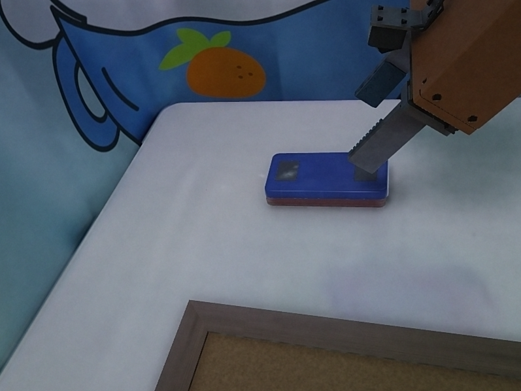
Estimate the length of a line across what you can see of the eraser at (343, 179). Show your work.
Real size ~ 11.2 cm
Opposite edges: (266, 178), (388, 180)
Size in the image = sqrt((388 - 266)**2 + (180 - 178)**2) = 122 px
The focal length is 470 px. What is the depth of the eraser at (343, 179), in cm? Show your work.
Distance = focal length * real size / size in the image = 470 * 11.2 / 122 = 43.1 cm
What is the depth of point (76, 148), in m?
0.456
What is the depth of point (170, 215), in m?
0.478
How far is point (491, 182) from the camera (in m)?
0.421
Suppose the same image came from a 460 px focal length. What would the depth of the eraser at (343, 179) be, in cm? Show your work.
Distance = focal length * real size / size in the image = 460 * 11.2 / 122 = 42.2 cm
